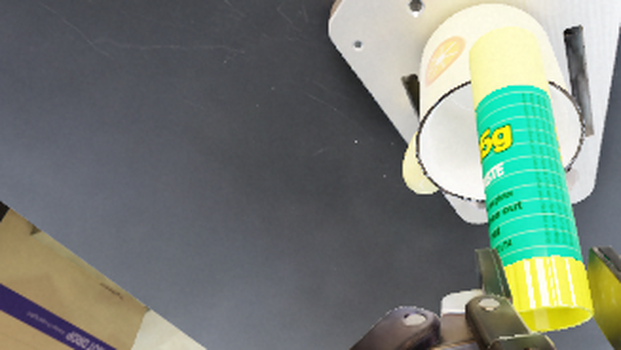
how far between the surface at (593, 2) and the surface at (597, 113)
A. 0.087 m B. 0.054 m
A
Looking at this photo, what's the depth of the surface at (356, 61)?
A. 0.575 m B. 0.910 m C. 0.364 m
C
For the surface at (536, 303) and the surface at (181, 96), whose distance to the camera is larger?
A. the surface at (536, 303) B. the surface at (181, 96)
B
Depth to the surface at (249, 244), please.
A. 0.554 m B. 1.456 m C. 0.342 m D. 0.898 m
A
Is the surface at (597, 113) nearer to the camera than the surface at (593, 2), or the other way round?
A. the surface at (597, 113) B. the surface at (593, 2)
B
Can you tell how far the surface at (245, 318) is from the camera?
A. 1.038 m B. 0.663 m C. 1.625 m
B
